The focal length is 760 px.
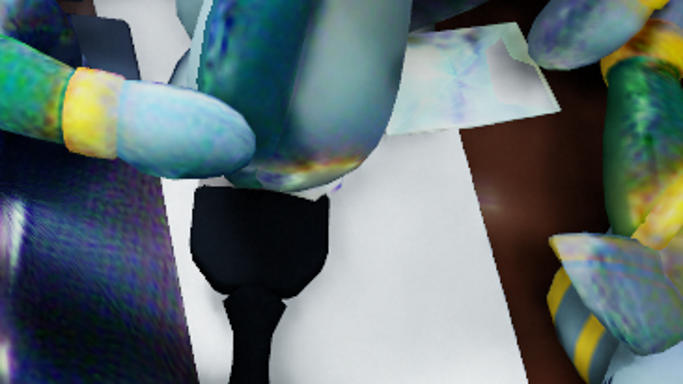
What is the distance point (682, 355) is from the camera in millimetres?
217

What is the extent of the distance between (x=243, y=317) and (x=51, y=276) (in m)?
0.069

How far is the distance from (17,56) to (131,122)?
37 millimetres

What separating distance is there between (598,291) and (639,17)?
0.276ft

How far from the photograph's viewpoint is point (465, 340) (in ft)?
0.829

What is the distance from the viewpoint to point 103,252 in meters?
0.246

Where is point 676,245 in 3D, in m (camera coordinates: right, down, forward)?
(0.089, 0.015, 0.224)

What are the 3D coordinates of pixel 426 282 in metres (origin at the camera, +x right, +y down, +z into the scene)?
(0.027, 0.030, 0.260)

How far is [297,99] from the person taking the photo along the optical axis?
0.205 m

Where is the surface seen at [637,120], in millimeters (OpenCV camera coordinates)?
(84, -21, 239)

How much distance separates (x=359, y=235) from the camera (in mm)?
265

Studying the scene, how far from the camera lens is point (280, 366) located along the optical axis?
24.1 cm

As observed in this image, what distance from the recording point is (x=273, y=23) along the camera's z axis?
7.54 inches

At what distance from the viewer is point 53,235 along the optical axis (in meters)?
0.247

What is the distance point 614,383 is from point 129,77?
18.9 cm

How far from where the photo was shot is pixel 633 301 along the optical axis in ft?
0.731
